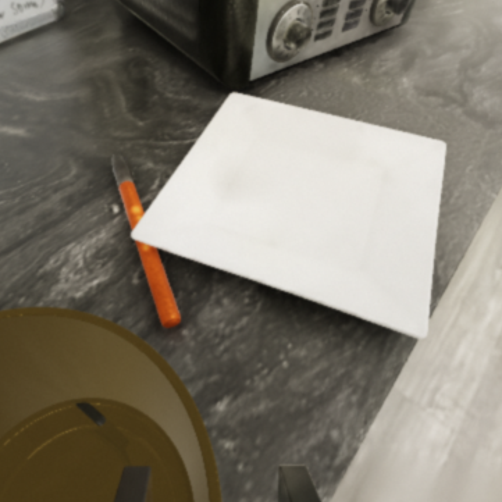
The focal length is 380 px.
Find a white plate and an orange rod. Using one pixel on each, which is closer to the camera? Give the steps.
White plate: pixel (303, 178), depth: about 28.8 cm
Orange rod: pixel (152, 257), depth: about 23.9 cm
Comparison: 23.9 < 28.8
Closer to the camera: orange rod
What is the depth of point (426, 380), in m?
1.07
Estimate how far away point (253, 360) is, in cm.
21.2
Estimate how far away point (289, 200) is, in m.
0.27
